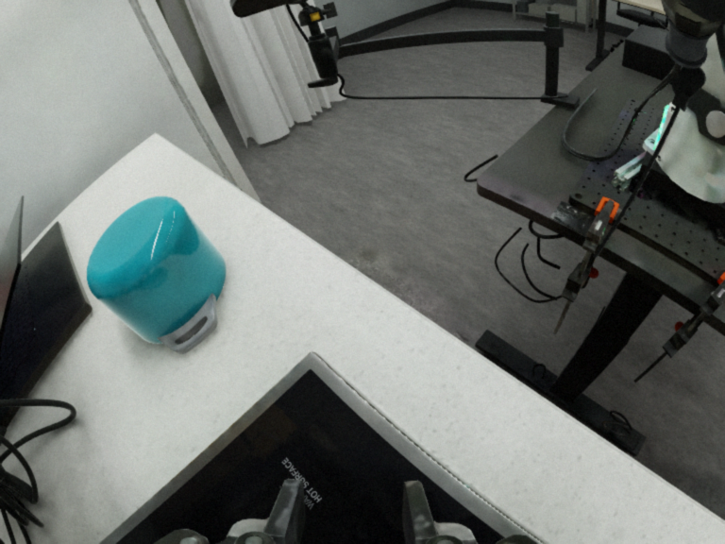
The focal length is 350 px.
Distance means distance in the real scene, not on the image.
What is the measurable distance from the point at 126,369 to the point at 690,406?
4.742ft

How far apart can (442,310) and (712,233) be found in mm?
950

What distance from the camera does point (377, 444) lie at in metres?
0.183

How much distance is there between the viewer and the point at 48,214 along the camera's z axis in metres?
0.572

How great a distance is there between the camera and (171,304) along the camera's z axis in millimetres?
244

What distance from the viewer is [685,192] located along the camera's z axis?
33.4cm

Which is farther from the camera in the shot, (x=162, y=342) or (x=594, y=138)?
(x=594, y=138)

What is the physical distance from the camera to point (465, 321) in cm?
117.9

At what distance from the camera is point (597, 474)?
0.142m

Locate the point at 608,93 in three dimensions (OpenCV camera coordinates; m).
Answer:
(0.577, -0.418, 0.609)

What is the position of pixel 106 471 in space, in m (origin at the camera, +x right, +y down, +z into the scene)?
(-0.208, 0.162, 0.199)

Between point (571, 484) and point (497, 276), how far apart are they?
118.8 cm

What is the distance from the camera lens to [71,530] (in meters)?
0.165

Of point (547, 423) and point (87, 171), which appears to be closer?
point (547, 423)

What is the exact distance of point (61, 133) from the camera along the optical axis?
0.522 metres

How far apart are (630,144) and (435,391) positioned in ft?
1.936

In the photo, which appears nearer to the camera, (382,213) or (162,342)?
(162,342)
